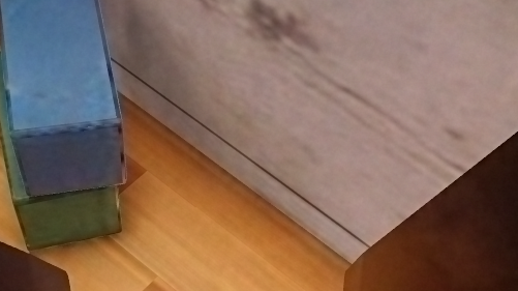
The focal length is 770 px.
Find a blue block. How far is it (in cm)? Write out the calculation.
Pixel: (47, 115)
Endpoints: (5, 89), (113, 74)
Size in pixels = sqrt((113 - 5)^2 + (89 - 74)^2) = 109 px
Physical size: about 2.9 cm
Distance from the camera = focal length * physical size / size in pixels = 770 * 2.9 / 109 = 20.5 cm
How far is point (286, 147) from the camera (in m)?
0.236
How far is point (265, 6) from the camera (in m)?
0.201
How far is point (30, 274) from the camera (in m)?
0.089
